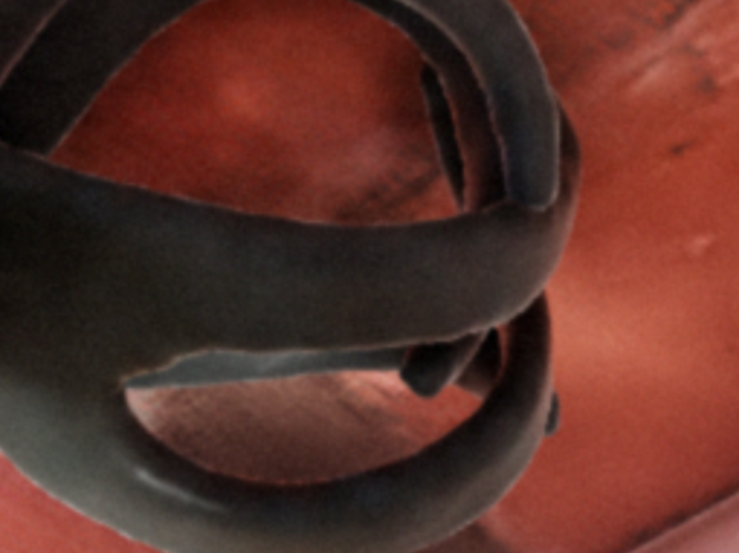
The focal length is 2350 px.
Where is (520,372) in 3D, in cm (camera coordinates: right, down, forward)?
(0.8, 0.5, 13.1)

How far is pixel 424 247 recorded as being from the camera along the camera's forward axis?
0.12 meters

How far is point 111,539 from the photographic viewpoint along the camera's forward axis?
177 millimetres

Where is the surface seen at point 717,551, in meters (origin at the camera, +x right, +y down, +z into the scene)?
(0.025, 0.020, 0.175)

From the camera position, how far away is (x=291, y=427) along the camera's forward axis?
0.17 meters

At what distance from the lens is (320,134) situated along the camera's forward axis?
0.489 feet

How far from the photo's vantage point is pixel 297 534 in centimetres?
13.1

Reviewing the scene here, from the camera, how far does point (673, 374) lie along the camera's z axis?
0.17 metres

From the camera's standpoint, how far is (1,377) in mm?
128

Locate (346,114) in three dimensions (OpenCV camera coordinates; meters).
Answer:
(-0.001, -0.010, 0.148)

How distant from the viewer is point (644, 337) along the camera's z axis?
164mm

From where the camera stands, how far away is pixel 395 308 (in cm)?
11.9
